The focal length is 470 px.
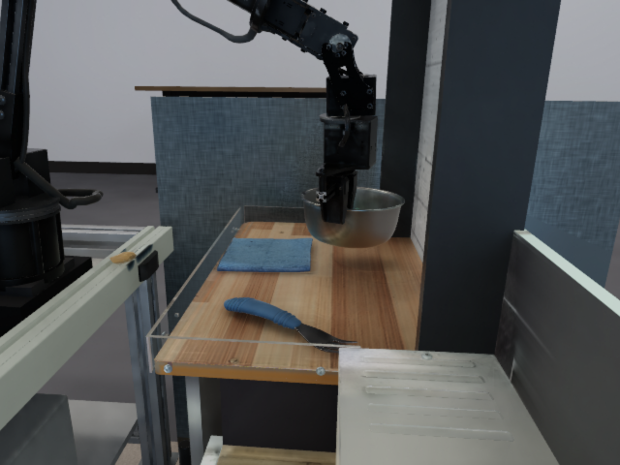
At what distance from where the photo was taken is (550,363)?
25.7cm

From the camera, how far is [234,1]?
40.5 cm

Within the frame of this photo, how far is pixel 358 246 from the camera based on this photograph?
0.506 metres

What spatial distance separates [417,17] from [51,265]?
517 mm

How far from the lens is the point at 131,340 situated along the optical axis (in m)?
0.731

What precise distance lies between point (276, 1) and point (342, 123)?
4.72 inches

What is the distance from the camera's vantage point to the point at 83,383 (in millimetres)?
1176

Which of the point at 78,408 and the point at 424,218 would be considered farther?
the point at 78,408

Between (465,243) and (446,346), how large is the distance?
0.260 feet

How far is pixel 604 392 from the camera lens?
8.19 inches

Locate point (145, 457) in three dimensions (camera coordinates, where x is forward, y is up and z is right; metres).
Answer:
(0.800, -0.391, -0.285)

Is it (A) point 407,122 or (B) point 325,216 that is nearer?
(B) point 325,216

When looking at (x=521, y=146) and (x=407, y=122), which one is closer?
(x=521, y=146)

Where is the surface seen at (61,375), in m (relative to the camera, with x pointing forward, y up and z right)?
(1.204, -0.376, -0.653)

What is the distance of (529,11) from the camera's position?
0.902 feet

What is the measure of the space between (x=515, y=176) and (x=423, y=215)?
275 mm

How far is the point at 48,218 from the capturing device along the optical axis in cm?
47.9
